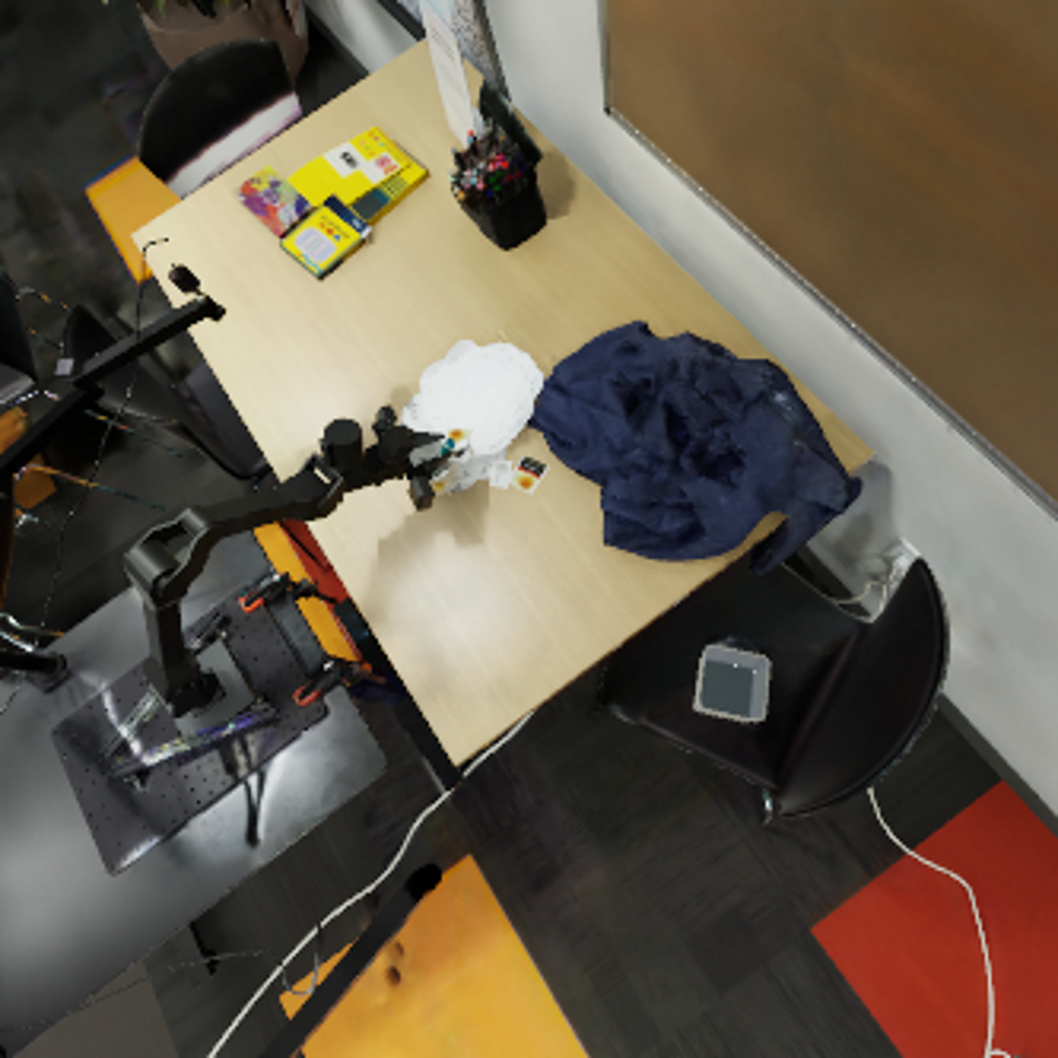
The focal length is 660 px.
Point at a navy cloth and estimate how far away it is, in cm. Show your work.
Location: (671, 468)
Opposite edges: (606, 330), (772, 568)
Apparent size = sqrt((772 - 606)^2 + (568 - 330)^2) = 290 px
Physical size: about 55.4 cm
Depth = focal length * physical size / apparent size = 660 * 55.4 / 290 = 126.1 cm
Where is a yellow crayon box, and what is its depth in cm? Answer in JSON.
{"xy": [376, 204], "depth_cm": 149.2}
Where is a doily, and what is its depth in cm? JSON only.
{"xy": [462, 401], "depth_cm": 132.1}
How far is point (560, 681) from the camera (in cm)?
113.4
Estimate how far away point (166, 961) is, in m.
1.80
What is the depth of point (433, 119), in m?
1.57
